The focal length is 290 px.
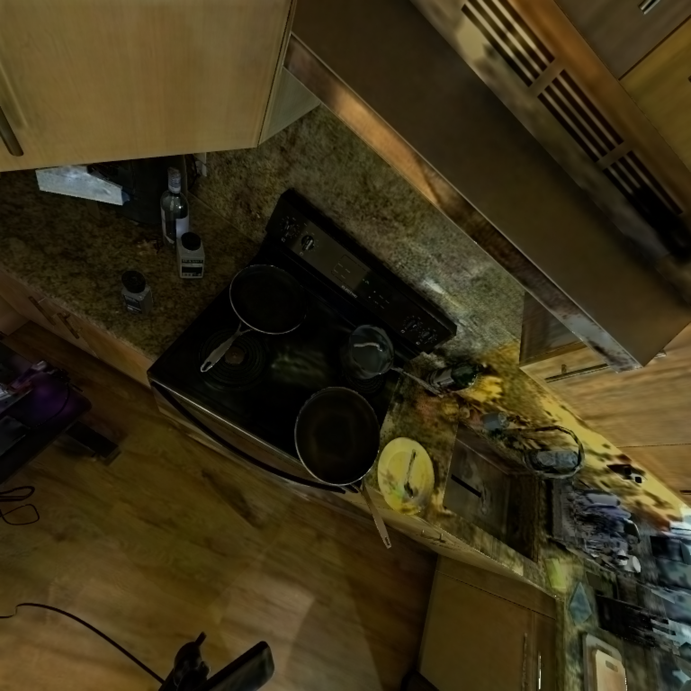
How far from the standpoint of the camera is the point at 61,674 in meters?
1.154

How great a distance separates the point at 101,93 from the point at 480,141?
0.471 m

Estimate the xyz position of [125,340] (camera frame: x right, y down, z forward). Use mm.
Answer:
(-660, -15, 865)

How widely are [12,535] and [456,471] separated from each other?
2.012 metres

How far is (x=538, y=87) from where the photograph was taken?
35.3 cm

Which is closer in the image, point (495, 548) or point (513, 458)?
point (495, 548)

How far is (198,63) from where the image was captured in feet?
1.279

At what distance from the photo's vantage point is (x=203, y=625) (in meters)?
1.394

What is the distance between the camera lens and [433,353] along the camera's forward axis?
128.7 centimetres

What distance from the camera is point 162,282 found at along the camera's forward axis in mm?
969

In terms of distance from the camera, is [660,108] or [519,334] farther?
[519,334]

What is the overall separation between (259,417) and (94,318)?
0.559 m

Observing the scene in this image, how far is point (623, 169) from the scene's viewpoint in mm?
378

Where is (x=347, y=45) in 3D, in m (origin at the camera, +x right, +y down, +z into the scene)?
(0.002, -0.328, 0.315)

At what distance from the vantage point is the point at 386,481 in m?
1.083

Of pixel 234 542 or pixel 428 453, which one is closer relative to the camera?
pixel 428 453

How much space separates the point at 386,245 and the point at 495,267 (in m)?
0.343
